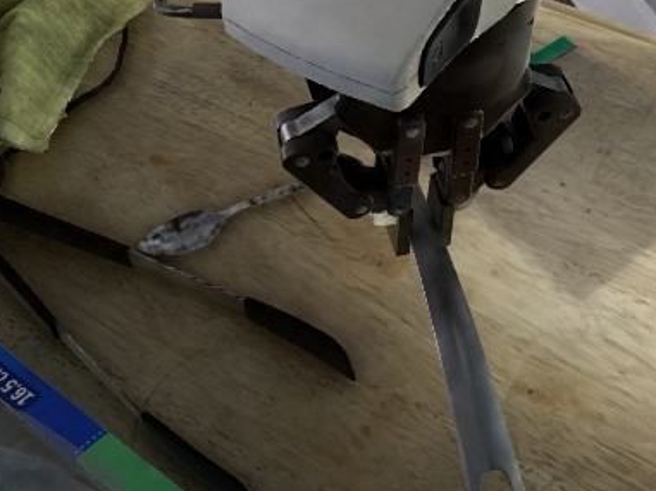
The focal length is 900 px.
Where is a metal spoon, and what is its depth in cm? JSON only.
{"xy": [190, 233], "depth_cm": 54.6}
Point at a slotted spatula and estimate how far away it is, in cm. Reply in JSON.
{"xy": [489, 433], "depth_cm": 38.1}
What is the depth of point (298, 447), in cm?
46.0
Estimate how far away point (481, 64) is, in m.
0.315
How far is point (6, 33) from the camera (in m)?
0.597
